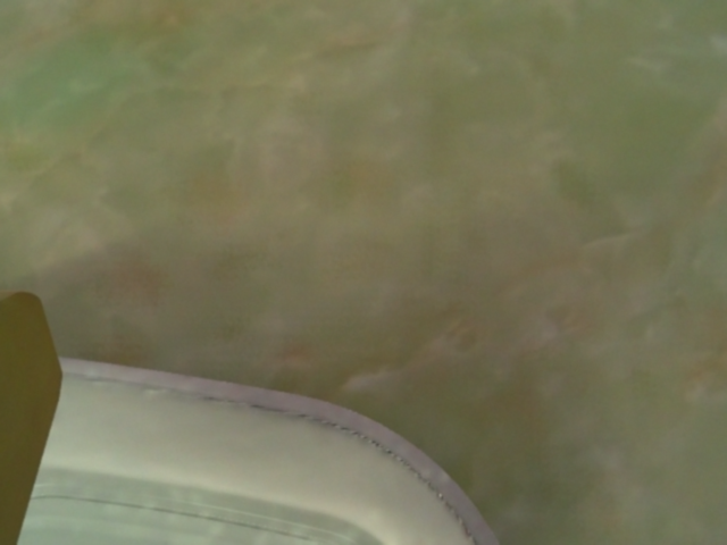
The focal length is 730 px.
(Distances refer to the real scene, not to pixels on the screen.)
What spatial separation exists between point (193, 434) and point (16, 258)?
0.380ft

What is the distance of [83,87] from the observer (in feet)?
0.86

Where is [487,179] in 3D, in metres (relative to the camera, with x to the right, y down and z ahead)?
(0.040, -0.030, 0.238)

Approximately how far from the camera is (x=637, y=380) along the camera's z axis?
0.21 meters

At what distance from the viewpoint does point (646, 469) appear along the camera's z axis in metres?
0.20

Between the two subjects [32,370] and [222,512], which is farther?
[222,512]

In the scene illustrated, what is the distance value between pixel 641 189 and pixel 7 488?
8.22 inches

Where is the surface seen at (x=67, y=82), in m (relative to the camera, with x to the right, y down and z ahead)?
(-0.107, -0.069, 0.265)

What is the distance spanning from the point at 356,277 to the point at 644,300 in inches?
3.40

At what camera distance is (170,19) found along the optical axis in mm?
276

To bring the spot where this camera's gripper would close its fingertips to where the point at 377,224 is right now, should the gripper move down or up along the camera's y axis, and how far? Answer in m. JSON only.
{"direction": "up", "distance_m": 0.023}

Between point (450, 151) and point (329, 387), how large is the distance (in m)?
0.09

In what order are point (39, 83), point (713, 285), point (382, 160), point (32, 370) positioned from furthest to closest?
point (39, 83) > point (382, 160) > point (713, 285) > point (32, 370)

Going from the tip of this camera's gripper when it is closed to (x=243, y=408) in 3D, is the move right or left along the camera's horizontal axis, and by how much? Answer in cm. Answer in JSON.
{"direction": "left", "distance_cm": 3.6}

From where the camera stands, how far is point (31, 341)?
0.08 m

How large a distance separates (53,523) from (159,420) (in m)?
0.07

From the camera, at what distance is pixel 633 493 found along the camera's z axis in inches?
7.61

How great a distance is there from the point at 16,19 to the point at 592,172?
0.22 meters

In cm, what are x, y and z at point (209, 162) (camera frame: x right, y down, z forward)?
(-5.2, -3.7, 24.7)

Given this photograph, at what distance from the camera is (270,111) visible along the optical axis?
255 mm

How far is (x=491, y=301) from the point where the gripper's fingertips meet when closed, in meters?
0.14

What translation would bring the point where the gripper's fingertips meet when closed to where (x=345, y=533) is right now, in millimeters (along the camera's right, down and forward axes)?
(-17, 59, 104)

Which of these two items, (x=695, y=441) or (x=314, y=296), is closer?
(x=695, y=441)

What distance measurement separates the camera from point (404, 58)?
262 millimetres

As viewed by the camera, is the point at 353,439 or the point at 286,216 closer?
the point at 353,439

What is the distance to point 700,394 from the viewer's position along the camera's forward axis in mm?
204

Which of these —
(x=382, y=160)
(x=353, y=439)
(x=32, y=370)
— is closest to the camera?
(x=32, y=370)
